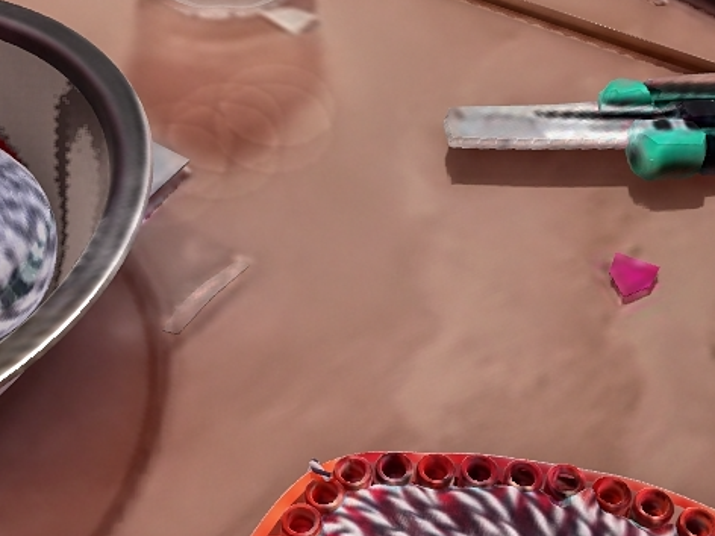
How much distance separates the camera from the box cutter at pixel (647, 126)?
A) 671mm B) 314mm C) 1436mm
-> B
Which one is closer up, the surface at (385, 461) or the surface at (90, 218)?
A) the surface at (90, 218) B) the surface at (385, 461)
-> B
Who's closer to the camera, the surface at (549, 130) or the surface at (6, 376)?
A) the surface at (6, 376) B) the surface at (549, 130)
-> A
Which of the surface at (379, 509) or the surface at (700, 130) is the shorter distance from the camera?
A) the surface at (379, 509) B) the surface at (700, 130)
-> A
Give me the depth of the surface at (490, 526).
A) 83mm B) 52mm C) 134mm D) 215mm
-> D
